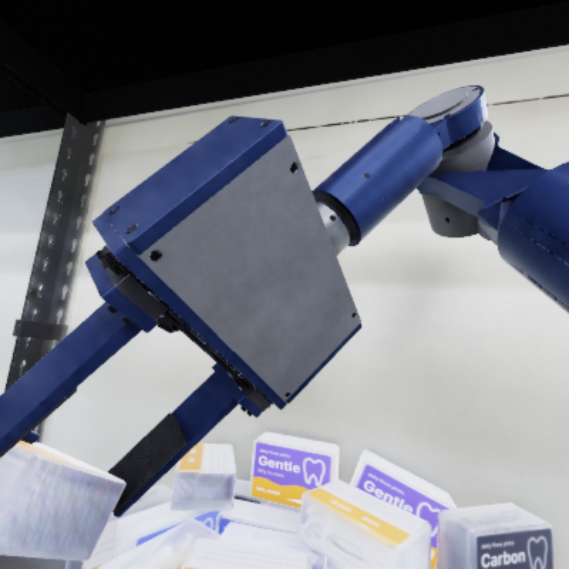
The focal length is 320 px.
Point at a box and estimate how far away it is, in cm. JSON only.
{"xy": [197, 490], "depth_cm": 29.5}
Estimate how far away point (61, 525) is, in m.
0.144
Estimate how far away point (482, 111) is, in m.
0.203
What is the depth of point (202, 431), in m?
0.189
